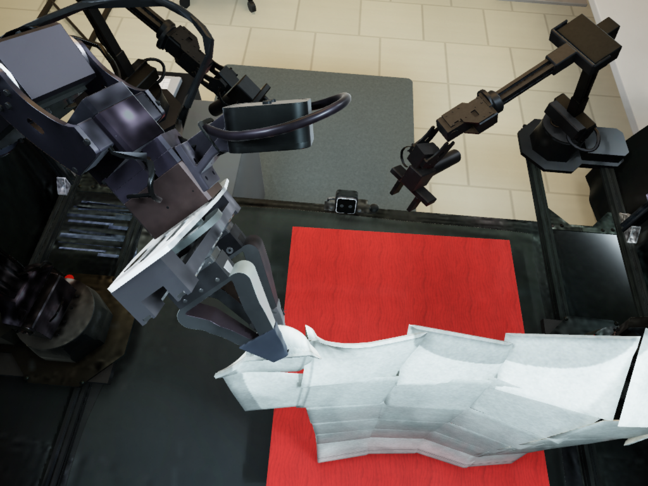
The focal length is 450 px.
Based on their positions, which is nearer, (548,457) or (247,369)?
(247,369)

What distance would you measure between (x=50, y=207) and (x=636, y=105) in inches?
58.24

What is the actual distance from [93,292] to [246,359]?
578mm

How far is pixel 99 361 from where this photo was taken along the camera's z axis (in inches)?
30.78

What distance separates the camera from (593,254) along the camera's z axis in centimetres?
95.1

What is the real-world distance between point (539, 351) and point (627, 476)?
60.2 centimetres

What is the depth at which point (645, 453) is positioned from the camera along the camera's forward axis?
76.8cm

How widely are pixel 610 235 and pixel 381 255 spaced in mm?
529

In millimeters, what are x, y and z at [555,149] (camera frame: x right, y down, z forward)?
(511, -208, 1003)

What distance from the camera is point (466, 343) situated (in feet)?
1.15

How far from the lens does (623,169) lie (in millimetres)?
1063

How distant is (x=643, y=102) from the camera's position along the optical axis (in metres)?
1.22

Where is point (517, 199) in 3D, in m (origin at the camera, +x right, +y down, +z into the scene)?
(0.830, -0.185, 1.940)

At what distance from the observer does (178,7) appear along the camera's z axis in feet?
0.99

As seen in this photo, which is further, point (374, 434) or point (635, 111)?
point (635, 111)

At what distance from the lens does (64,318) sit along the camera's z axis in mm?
741

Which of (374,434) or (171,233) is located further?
(374,434)

